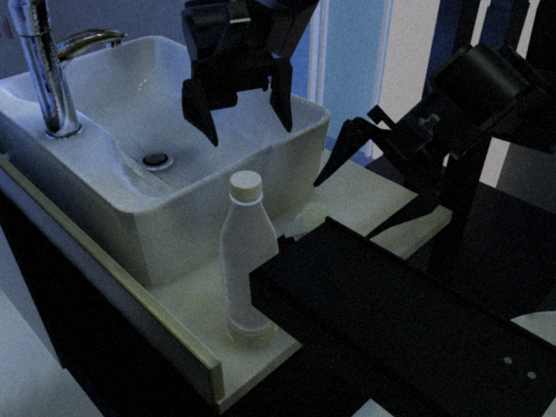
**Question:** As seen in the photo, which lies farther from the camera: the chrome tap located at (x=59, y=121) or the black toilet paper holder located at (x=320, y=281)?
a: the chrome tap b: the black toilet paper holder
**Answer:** a

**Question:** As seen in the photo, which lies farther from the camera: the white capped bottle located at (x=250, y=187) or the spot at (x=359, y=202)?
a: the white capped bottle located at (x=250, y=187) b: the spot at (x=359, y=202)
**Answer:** b

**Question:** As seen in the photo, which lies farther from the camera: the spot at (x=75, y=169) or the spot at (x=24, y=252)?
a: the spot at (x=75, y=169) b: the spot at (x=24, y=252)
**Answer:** b

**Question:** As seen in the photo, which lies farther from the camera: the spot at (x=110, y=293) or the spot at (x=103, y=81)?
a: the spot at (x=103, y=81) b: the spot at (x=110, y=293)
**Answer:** a

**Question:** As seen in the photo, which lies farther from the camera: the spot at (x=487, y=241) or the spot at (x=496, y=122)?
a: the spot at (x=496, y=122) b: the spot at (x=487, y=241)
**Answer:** b

